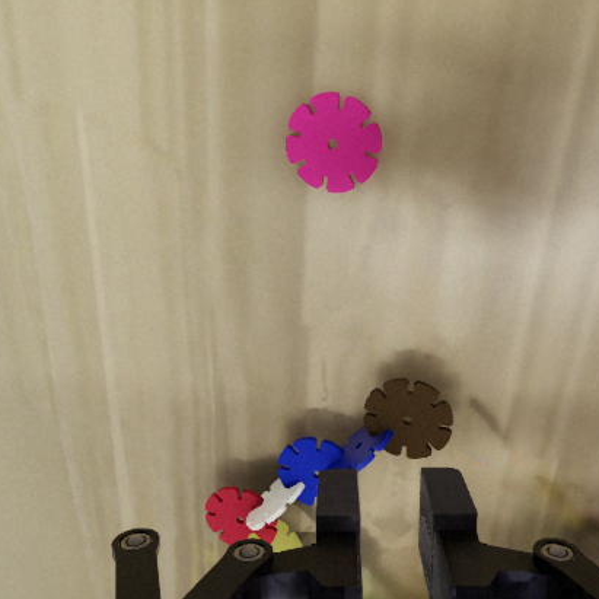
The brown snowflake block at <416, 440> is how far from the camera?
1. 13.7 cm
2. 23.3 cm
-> 2
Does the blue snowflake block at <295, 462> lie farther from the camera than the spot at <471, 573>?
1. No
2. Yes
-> 2
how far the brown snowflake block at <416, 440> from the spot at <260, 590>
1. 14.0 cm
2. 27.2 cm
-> 1
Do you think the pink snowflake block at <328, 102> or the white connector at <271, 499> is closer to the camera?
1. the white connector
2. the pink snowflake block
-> 2
